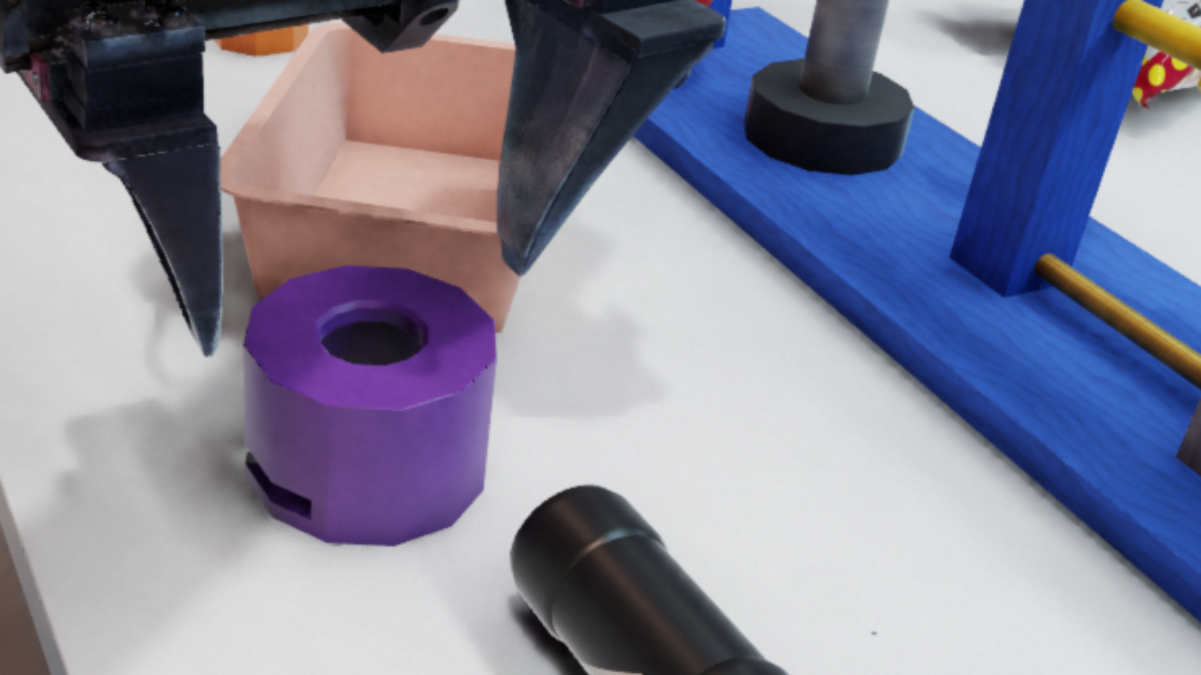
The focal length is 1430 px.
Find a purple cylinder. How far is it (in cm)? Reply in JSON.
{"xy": [401, 450], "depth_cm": 34.7}
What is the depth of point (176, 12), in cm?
27.2
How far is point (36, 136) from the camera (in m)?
0.548
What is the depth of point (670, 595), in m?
0.305
